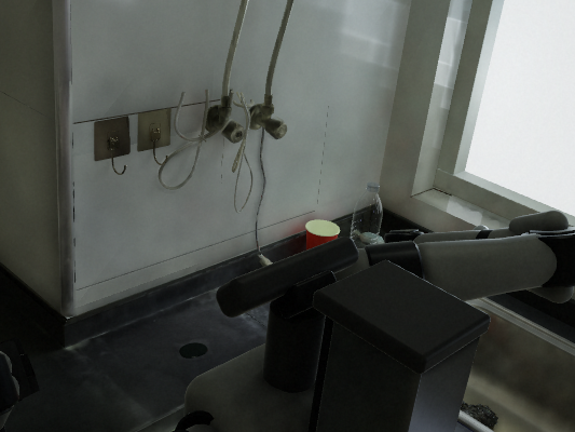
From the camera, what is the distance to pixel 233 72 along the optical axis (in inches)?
52.65

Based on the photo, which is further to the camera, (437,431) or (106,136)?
(106,136)

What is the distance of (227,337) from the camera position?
136.6cm

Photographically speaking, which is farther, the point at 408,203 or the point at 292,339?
the point at 408,203

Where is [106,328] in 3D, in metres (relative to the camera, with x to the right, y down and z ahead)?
(-0.325, 0.202, 1.340)

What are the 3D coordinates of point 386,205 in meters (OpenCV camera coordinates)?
(0.245, -0.025, 1.823)

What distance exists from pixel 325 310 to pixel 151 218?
723 mm

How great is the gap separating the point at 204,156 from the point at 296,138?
243mm

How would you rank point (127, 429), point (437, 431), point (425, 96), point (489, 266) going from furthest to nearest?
point (425, 96), point (127, 429), point (489, 266), point (437, 431)

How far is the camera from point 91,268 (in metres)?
1.279

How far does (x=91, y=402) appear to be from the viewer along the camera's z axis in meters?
1.174

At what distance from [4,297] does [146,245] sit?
296mm

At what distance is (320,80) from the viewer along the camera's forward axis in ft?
4.976

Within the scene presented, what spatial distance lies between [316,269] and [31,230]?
713 millimetres

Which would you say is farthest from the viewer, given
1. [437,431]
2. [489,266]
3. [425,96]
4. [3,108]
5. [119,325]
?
[425,96]

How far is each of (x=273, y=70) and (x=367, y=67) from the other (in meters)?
0.326

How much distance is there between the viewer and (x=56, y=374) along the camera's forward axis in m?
1.226

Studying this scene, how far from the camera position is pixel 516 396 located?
1.522 meters

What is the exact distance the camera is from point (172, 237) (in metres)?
1.388

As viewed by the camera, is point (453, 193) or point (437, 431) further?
point (453, 193)

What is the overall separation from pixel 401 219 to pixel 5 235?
0.890 m

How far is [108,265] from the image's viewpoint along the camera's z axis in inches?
51.34

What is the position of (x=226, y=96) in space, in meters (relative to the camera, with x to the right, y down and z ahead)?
(-0.107, -0.208, 1.299)
